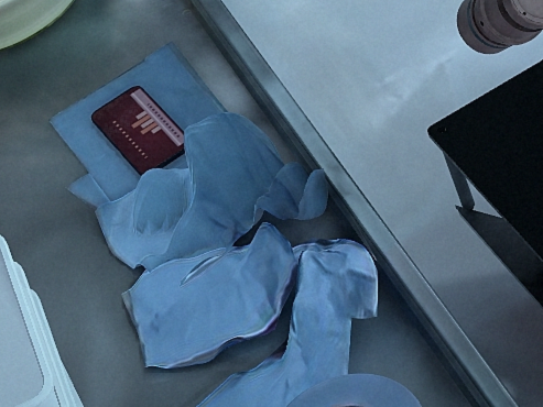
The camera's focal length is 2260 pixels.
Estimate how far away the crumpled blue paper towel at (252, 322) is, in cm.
245.8
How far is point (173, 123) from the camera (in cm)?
264.4
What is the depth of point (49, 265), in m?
2.560
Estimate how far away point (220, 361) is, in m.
2.369
